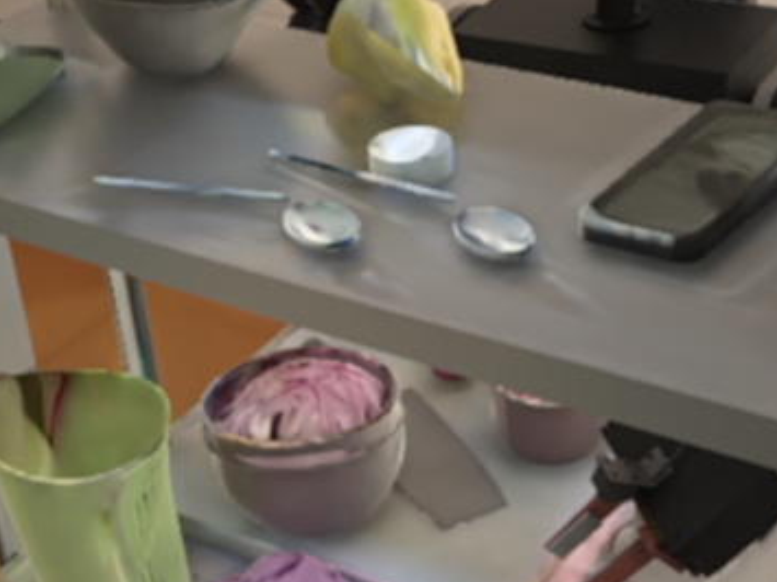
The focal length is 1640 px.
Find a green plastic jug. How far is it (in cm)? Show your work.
Pixel: (73, 484)
Opposite edges: (9, 515), (172, 496)
Size in pixels = sqrt((172 - 9)**2 + (515 - 496)**2) = 164 px
Actual size ~ 13.6 cm
Depth = focal length * actual size / size in pixels = 1640 * 13.6 / 164 = 136.0 cm
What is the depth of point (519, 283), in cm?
90.9
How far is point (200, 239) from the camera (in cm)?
98.9
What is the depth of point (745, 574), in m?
1.313
